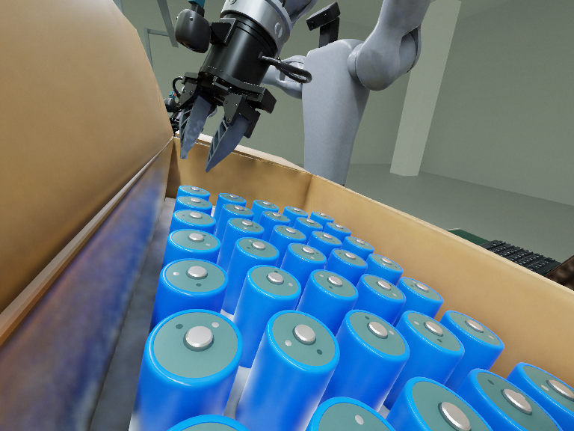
In this image, which is closer: point (438, 402) or point (54, 52)?
=> point (54, 52)
Depth to point (187, 43), please. [millimetres] Leave out the unit.
=> 232
Pick the nearer of point (415, 370) and point (325, 235).
=> point (415, 370)
Pick the nearer of point (125, 204) and point (220, 282).
=> point (125, 204)
Report the point-to-point distance between point (438, 402) and point (54, 52). [millimetres] Leave out the unit.
=> 212
If I drew a straight line from point (325, 235) to point (415, 370), how long would it be? [millimetres] Leave out the unit.
=> 159
Roughly how far is point (220, 282) from point (125, 204) in the actual scene? [millimetres] Leave out the unit.
=> 67
